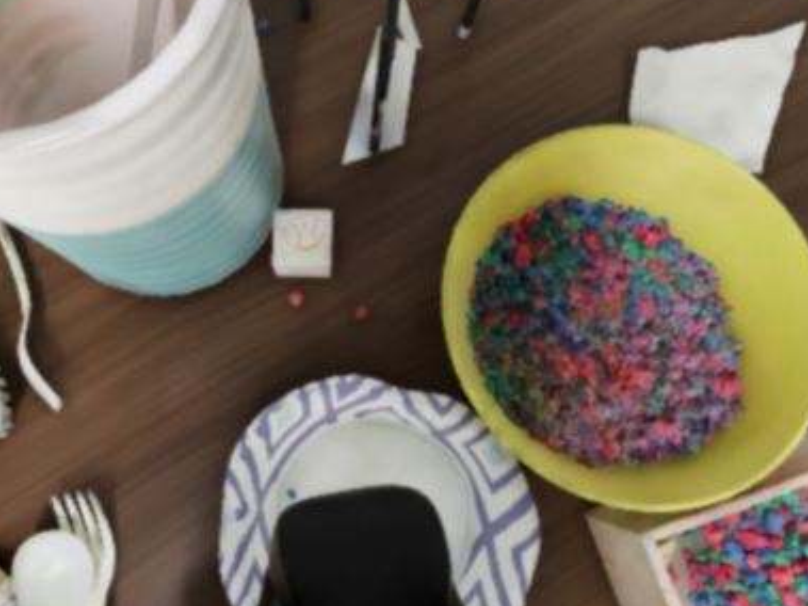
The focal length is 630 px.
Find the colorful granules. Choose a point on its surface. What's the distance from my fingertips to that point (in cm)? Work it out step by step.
Where the fingertips would meet: pixel (357, 593), depth ≈ 19.8 cm
Colorful granules: pixel (544, 314), depth ≈ 32.4 cm
Forward = object depth - fingertip depth = 32.4 - 19.8 = 12.6 cm
Right of the fingertips ≈ 10.0 cm
Down from the fingertips ≈ -8.0 cm
Straight-line distance = √(forward² + right² + down²) = √(12.6² + 10.0² + (-8.0)²) = 18.0 cm
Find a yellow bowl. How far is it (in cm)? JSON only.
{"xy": [732, 201], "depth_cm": 30.6}
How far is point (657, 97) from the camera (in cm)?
37.1
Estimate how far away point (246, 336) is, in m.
0.343
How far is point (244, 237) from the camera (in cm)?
31.2
